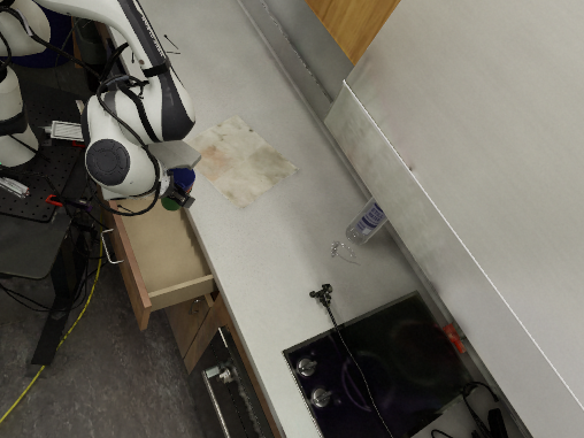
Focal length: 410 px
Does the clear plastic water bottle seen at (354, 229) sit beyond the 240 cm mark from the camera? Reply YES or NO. NO
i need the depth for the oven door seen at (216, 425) 134.0 cm
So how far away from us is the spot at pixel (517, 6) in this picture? 40.2 cm
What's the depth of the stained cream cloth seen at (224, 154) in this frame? 128.2 cm
